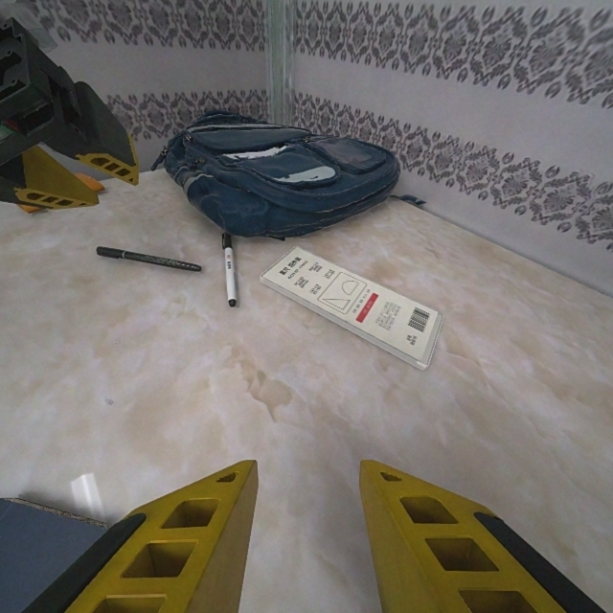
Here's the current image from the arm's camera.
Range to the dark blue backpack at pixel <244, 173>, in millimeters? About 299 mm.
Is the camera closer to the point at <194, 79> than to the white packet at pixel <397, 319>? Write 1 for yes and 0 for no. 0
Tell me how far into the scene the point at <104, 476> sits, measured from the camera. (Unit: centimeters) About 15.4 cm.
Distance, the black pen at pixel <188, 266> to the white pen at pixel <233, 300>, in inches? About 3.2 in.
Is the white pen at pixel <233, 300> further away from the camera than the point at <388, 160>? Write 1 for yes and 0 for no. 0
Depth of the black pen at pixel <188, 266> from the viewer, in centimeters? About 27.7 cm.
